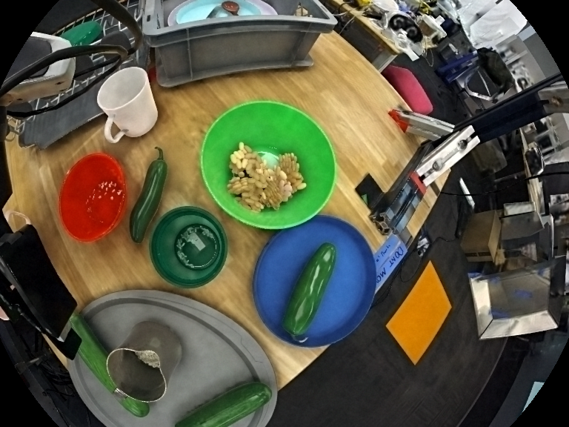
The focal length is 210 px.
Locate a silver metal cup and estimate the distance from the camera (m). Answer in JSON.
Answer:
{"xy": [148, 388], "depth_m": 0.151}

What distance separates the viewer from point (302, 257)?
28.7 cm

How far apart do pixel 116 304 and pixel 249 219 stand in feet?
0.725

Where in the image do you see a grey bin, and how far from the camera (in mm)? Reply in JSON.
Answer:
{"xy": [270, 50], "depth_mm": 288}

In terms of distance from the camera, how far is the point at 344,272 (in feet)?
0.987

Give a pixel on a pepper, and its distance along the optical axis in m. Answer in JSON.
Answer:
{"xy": [304, 300], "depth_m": 0.240}

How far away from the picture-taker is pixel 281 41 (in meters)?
0.272

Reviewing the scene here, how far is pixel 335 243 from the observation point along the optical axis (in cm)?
30.4

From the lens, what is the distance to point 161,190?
0.236 m

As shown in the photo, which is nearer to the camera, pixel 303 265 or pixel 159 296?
pixel 159 296

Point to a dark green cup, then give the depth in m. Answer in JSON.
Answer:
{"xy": [187, 236], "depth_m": 0.249}

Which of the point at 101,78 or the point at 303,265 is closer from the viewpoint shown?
the point at 101,78

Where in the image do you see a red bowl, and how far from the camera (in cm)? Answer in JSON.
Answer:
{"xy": [98, 190], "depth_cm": 21.9}

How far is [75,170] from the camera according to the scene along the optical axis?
17.8 cm

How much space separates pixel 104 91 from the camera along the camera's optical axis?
0.577 feet

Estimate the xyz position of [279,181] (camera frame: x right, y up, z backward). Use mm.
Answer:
(-6, 42, -274)

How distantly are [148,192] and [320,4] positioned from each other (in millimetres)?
417

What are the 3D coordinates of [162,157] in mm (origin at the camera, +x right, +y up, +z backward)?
(-158, 73, -241)

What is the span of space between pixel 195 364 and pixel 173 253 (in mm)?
156

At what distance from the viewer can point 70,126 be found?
19.8cm

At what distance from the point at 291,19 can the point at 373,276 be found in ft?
1.313

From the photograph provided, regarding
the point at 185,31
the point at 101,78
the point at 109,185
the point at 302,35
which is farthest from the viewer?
the point at 302,35

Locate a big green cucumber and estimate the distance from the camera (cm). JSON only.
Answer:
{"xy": [227, 410], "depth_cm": 18.6}
